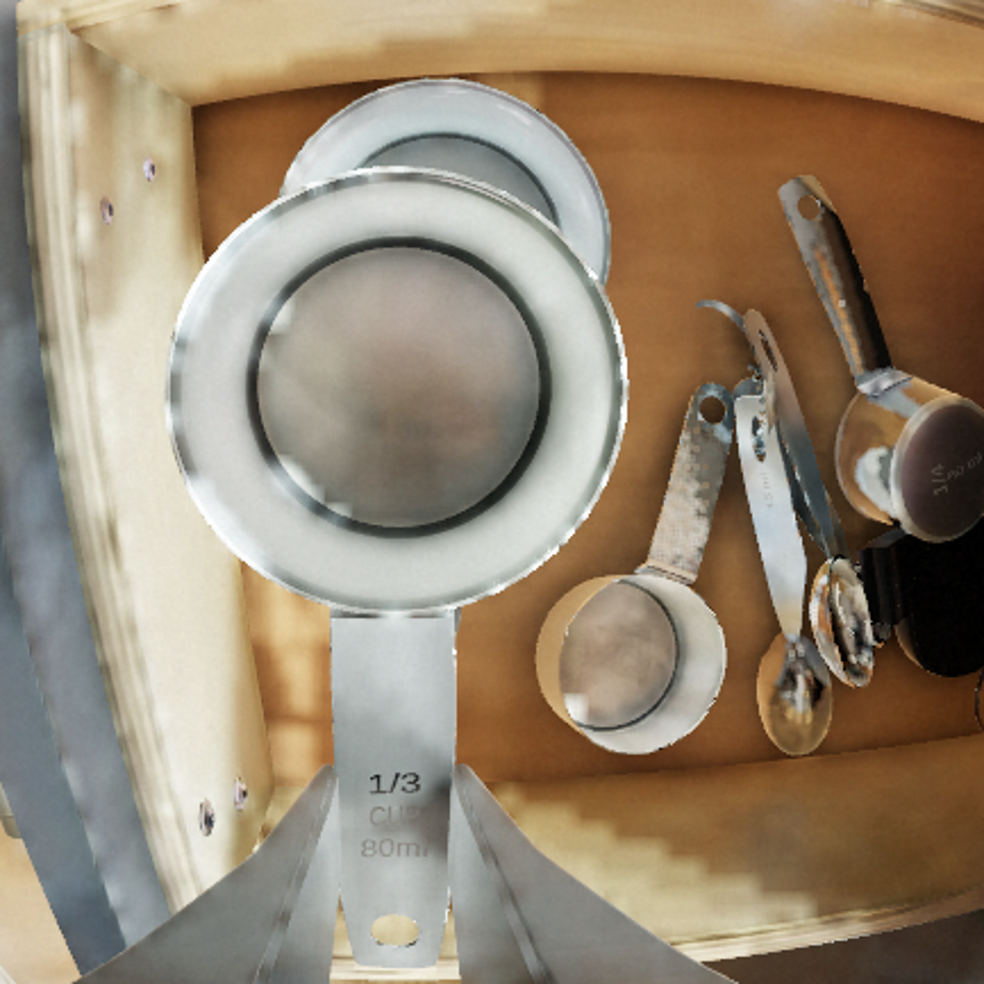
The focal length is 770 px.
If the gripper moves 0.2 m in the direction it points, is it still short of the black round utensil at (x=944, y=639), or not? no
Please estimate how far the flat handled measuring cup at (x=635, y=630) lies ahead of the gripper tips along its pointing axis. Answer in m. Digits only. 0.104
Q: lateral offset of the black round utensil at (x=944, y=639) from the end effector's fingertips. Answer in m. right by 0.205
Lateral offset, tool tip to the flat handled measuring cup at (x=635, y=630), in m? right by 0.083
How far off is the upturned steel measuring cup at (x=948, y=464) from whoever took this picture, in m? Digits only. 0.193
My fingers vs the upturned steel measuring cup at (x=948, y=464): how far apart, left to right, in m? right by 0.173
